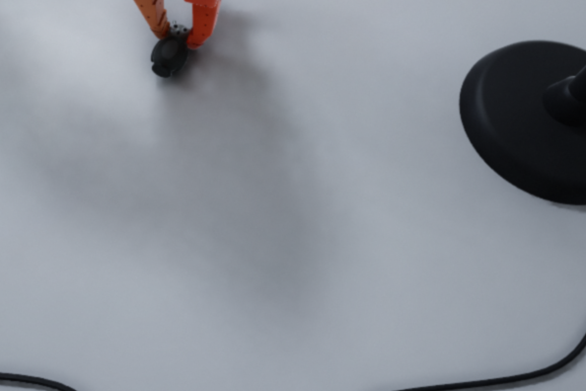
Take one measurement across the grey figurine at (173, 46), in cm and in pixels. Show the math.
True size ≈ 3.8 cm
Opposite edges: (159, 75), (184, 25)
Size in the image = sqrt((184 - 159)^2 + (75 - 25)^2) = 56 px
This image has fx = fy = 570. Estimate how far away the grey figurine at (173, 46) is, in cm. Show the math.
Depth = focal length * true size / size in the image = 570 * 3.8 / 56 = 38.7 cm
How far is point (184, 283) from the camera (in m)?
0.311
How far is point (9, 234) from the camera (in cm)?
32.1
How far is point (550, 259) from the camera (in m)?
0.323
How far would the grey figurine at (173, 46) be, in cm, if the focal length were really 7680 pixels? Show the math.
Depth = focal length * true size / size in the image = 7680 * 3.8 / 56 = 521.1 cm
